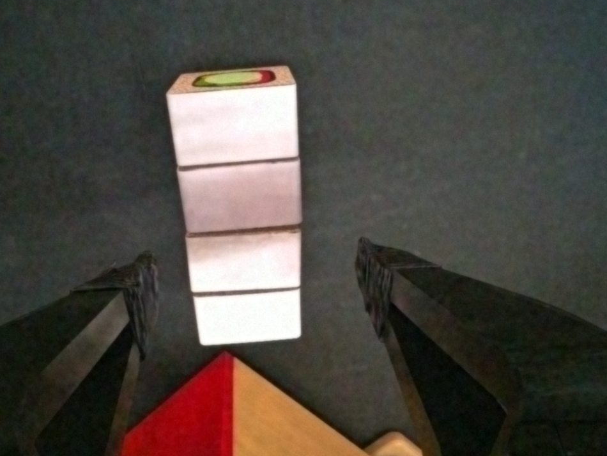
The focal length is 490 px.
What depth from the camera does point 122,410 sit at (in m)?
0.110

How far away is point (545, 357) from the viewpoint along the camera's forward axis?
0.075 metres

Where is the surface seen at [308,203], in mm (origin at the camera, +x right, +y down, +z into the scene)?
(2, -10, 195)

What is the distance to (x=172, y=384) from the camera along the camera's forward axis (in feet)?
0.744

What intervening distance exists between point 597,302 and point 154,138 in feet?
0.682

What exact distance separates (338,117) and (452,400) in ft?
0.356

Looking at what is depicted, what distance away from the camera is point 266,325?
0.569 ft

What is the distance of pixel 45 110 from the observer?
0.168m

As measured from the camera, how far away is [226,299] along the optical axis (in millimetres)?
167

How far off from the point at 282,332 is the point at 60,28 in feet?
0.416

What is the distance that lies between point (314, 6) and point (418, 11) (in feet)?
0.115

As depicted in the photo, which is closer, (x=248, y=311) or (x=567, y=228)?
(x=248, y=311)

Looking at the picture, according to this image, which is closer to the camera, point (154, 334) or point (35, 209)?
point (35, 209)

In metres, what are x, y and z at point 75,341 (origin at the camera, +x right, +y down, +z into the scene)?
(-0.041, 0.020, 0.084)

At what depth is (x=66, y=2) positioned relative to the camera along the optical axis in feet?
0.509

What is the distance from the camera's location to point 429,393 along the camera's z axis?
111 mm
